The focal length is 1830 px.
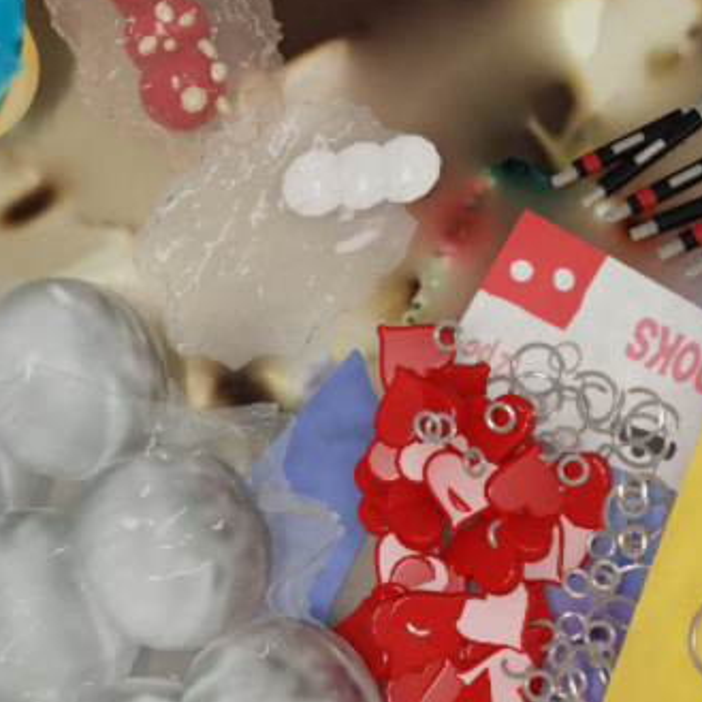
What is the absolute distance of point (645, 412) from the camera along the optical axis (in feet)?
1.904

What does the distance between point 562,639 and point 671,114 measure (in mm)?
170

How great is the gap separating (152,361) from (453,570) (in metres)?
0.115

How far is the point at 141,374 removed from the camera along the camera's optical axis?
562mm

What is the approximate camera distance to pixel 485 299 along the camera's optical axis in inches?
23.38

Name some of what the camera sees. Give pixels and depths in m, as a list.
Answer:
- clear plastic bag (173, 56): 0.582 m

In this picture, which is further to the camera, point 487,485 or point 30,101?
point 30,101

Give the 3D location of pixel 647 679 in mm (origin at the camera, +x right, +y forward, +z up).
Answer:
(91, 562, -101)

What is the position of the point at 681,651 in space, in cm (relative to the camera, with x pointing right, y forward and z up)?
(10.1, 56.2, -9.2)

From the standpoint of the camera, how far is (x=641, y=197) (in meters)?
0.583

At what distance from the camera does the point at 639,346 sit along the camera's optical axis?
58.6 centimetres

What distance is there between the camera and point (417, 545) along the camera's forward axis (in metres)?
0.570

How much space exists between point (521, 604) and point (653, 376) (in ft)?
0.277

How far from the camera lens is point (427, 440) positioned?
1.839ft

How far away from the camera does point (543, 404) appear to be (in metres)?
0.570

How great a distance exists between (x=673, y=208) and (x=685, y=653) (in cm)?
13.9
